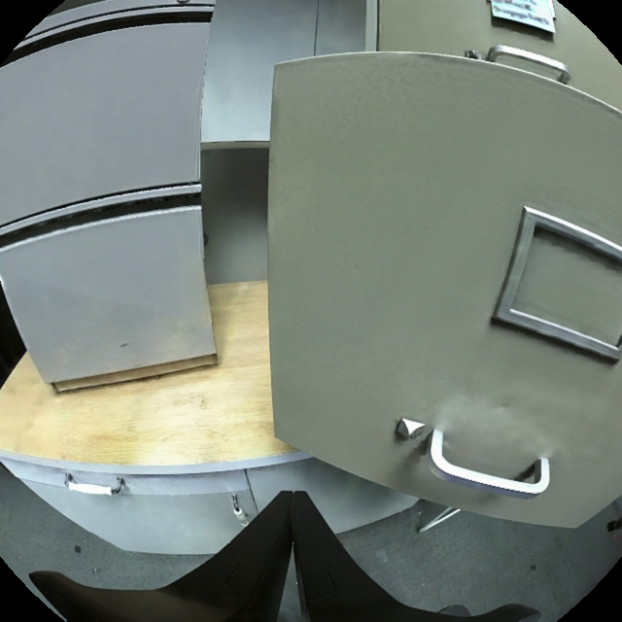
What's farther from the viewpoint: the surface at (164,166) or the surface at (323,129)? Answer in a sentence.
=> The surface at (164,166) sits farther back.
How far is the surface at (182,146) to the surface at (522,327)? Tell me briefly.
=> Looks like 42.1 centimeters.
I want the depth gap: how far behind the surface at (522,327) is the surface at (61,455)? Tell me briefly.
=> 16.4 centimeters.
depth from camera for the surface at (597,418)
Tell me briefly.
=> 9.1 centimeters, roughly.
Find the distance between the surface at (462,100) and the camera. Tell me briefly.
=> Around 7.8 centimeters.
